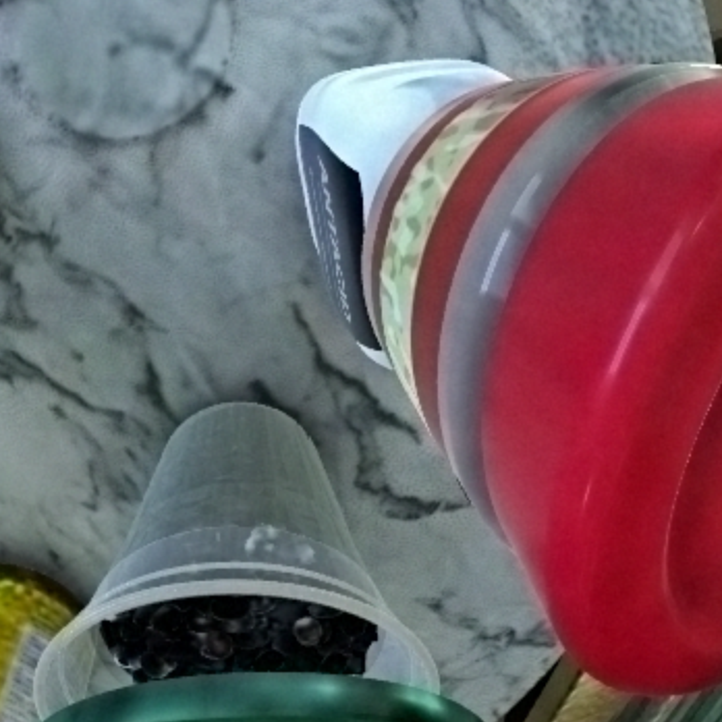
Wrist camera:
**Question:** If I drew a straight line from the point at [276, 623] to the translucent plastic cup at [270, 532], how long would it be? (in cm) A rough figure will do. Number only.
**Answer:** 4

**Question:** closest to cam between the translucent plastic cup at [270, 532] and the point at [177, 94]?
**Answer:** translucent plastic cup at [270, 532]

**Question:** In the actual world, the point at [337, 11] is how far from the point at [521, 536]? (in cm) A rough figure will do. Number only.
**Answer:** 20

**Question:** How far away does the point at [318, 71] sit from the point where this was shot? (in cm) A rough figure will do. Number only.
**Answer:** 19

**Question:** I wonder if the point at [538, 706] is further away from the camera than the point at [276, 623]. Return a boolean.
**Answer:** true

